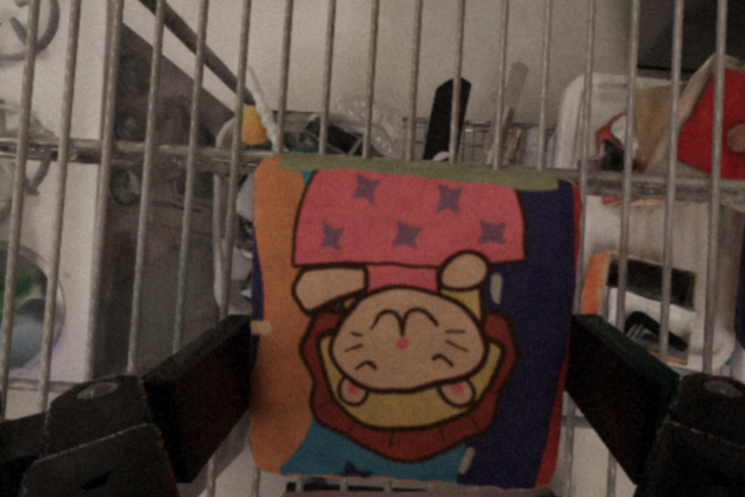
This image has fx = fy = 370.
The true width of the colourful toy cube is 3.0 inches.
